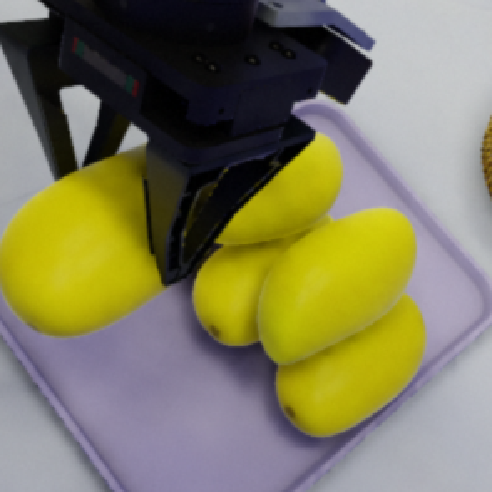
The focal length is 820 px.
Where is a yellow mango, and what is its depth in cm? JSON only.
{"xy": [96, 218], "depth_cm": 31.0}
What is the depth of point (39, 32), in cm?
30.7
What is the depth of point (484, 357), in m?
0.56
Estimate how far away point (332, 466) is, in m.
0.47
